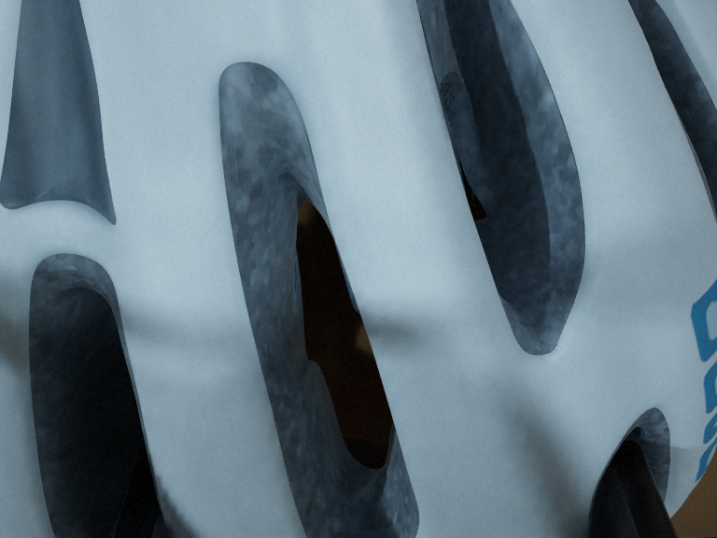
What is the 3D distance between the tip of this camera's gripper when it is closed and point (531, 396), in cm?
4.6

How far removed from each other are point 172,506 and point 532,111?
0.08 metres

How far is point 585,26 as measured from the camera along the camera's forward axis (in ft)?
0.34

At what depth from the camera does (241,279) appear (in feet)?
0.34

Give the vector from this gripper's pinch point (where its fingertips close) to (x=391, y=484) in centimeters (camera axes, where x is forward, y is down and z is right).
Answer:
(-1.9, 0.1, 0.0)

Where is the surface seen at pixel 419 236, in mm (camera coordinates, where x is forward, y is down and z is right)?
(98, -4, 7)

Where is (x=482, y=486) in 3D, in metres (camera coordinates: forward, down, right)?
(0.113, 0.030, 0.017)

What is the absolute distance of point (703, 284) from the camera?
0.12m

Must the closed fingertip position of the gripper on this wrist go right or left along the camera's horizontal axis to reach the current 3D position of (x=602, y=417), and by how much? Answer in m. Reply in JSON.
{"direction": "right", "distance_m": 0.032}

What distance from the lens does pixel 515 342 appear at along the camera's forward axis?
0.11 meters

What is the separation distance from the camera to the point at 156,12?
0.307 feet

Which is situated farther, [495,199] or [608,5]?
[495,199]

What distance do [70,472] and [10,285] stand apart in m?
0.04

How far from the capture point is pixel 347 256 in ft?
0.33

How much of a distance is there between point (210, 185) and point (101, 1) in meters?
0.02

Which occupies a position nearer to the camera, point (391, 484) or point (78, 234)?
point (78, 234)

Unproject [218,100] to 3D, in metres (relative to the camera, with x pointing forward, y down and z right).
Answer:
(0.097, -0.020, -0.017)

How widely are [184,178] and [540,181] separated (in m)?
0.05

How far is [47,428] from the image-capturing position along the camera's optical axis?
0.402ft

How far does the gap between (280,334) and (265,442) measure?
0.050 ft

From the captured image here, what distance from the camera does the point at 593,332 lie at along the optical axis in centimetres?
11.4

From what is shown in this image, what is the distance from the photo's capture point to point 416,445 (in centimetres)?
11.2

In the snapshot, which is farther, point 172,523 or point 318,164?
point 172,523

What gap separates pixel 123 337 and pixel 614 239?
68 mm
